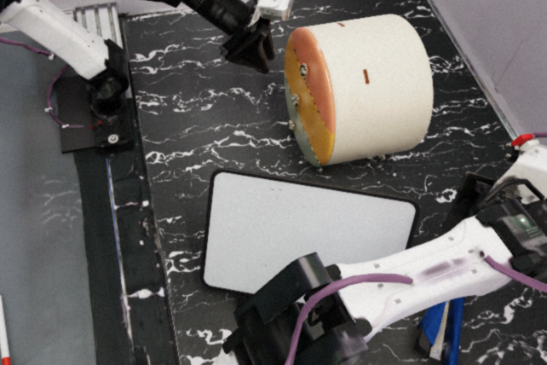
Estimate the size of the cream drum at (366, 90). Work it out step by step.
Physical size ≈ 25.8 cm
Opposite edges: (287, 103), (432, 81)
Apparent size = √((432 − 287)² + (103 − 81)²) = 147 px
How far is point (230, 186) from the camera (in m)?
0.804
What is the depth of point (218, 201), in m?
0.817
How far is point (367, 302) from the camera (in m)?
0.454
